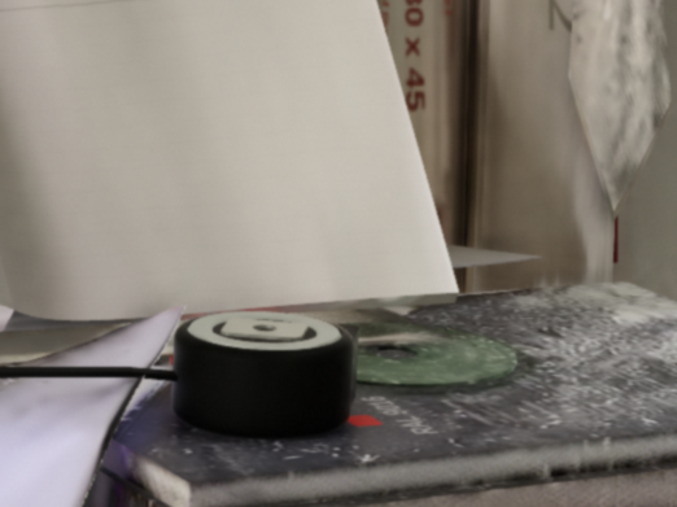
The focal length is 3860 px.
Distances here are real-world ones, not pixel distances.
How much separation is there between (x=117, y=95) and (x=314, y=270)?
0.300 ft

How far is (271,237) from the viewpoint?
4.356 ft

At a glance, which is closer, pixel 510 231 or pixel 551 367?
pixel 551 367

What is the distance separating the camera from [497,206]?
1.47 metres

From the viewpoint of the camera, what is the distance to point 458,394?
50.71 inches

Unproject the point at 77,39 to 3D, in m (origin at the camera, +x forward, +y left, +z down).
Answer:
(1.341, 0.090, -0.074)

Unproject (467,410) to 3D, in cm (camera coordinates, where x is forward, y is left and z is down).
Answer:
(126.9, -4.2, 5.2)

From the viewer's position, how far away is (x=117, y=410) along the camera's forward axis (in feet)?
3.97

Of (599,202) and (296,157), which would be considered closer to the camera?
(296,157)

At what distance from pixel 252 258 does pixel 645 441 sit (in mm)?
159

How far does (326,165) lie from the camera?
4.414ft

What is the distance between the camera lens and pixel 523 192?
1468 mm

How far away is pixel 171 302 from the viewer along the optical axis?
1306 mm

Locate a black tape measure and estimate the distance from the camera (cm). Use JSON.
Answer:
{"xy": [300, 354], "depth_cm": 121.7}

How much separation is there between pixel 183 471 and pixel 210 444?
33 mm

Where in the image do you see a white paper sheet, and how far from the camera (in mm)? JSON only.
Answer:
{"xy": [53, 425], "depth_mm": 1224}

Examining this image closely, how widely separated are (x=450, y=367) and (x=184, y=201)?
0.353 ft

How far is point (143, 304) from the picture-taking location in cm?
130.3
